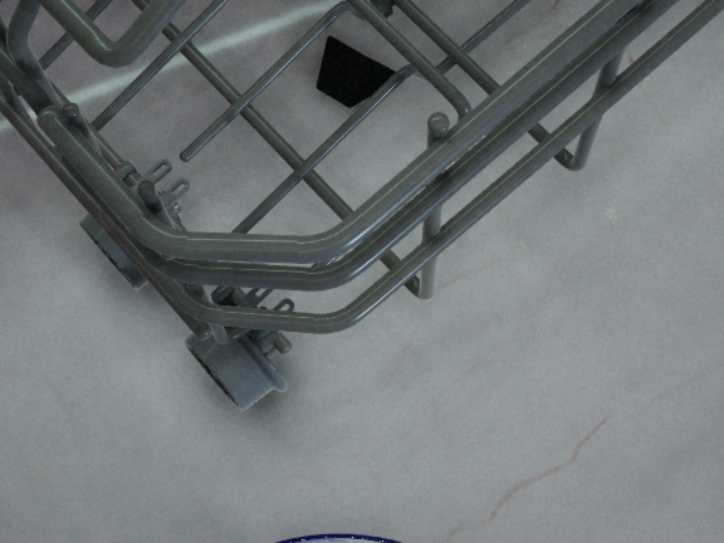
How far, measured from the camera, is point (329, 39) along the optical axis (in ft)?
1.51

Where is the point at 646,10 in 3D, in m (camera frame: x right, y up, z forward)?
(0.065, 0.059, 0.307)

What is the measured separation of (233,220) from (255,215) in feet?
0.15

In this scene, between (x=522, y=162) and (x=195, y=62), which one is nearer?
(x=522, y=162)

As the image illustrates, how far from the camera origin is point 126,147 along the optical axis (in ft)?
1.49

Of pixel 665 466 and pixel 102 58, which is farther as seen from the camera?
pixel 665 466

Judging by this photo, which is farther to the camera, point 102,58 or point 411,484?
point 411,484

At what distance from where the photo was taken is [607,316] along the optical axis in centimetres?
42.9

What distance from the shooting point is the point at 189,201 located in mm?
448

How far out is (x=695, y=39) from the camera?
458 mm

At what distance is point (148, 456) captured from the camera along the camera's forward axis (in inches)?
16.59

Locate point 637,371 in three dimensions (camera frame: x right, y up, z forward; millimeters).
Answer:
(87, -31, 423)

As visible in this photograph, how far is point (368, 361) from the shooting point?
1.405 ft

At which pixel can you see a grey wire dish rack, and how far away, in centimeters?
[82,153], 27.7 centimeters

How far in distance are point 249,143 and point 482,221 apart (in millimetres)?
83

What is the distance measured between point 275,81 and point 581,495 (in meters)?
0.17

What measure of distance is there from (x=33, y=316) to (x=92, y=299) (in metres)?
0.02

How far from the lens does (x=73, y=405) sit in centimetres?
42.8
